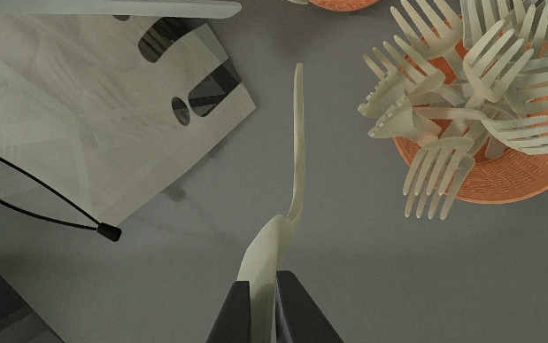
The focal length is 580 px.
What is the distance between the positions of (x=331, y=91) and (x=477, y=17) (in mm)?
159

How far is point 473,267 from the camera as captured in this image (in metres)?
0.401

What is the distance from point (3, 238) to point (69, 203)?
0.137 m

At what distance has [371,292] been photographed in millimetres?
418

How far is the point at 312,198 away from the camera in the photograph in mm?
417

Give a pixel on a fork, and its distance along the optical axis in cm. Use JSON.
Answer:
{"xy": [432, 113], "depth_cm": 34.9}

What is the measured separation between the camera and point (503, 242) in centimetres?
39.5

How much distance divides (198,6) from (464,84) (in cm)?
15.7

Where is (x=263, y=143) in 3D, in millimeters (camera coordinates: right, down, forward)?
(-8, -21, 420)

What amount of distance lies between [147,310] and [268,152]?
0.158m

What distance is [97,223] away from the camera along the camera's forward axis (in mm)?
383

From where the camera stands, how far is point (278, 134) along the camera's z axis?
0.417 metres

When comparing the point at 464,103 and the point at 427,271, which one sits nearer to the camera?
the point at 464,103

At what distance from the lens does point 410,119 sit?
0.947 ft

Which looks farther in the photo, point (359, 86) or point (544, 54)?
point (359, 86)

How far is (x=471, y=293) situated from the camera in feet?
1.325

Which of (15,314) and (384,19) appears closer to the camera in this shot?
(384,19)

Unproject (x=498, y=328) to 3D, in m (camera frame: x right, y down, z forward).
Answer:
(0.147, 0.102, 0.403)
